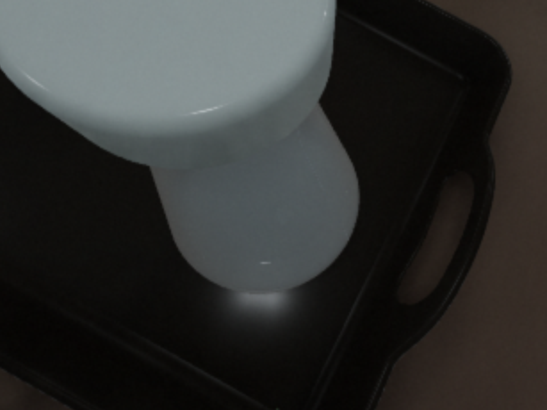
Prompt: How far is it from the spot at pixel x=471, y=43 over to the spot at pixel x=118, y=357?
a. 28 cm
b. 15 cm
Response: a. 28 cm

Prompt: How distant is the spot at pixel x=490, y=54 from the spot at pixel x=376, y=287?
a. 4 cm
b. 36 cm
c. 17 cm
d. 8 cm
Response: c. 17 cm

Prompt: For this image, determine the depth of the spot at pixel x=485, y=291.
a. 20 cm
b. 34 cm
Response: a. 20 cm

